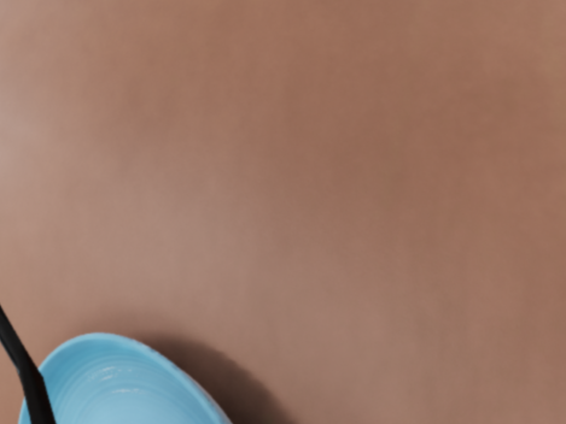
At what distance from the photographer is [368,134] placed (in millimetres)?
203

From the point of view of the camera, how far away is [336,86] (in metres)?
0.22

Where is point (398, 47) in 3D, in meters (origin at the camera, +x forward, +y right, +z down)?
(0.204, 0.051, -0.075)

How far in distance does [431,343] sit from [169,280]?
137 millimetres

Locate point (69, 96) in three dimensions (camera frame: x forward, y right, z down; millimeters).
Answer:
(330, -158, -90)

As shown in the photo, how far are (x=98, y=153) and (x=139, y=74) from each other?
58 millimetres

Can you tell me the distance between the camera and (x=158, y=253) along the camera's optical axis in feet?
0.82

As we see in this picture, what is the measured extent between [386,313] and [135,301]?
0.14 metres

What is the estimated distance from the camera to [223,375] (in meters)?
0.22

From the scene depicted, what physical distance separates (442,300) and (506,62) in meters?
0.10

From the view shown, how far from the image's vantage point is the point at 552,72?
16.8 cm

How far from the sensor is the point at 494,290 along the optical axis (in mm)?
165

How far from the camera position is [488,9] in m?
0.19

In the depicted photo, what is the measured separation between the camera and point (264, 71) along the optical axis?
239 millimetres

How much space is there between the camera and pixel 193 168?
0.25 meters

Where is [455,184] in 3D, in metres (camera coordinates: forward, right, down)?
(0.180, 0.067, -0.012)
